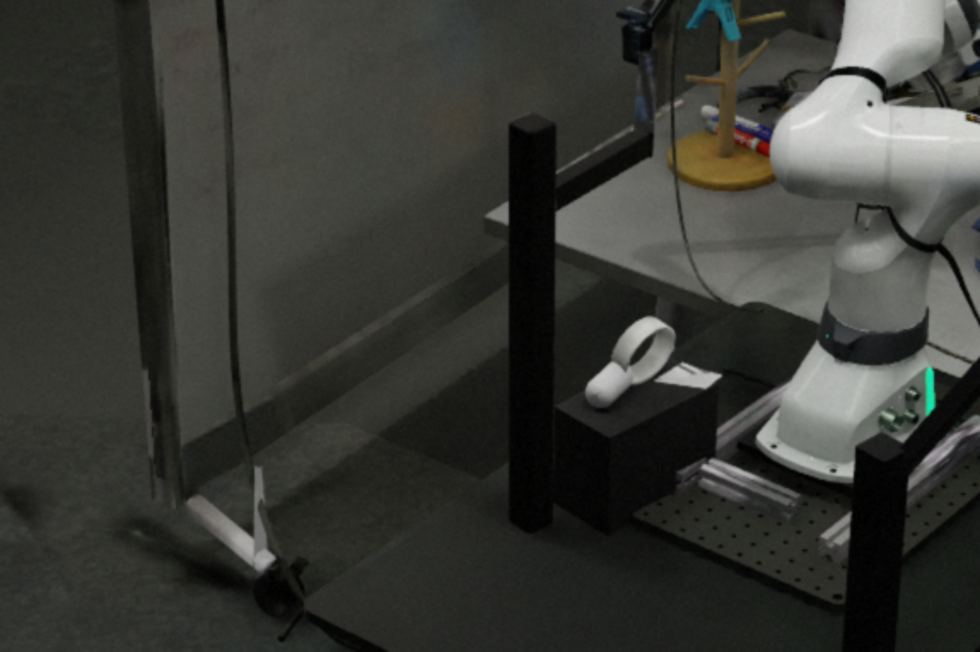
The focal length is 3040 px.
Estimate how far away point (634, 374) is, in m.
3.39
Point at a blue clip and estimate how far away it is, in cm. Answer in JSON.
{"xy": [721, 2], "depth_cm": 409.9}
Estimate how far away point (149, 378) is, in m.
4.54
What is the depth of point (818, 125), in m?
3.30
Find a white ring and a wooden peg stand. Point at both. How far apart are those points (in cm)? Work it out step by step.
White ring: pixel (603, 388), depth ≈ 332.8 cm
Wooden peg stand: pixel (697, 161), depth ≈ 423.9 cm
Difference in the image plane ≈ 32.9 cm
Depth difference = 423.9 − 332.8 = 91.1 cm
Total distance = √(difference in the image plane² + depth difference²) = √(32.9² + 91.1²) = 96.9 cm
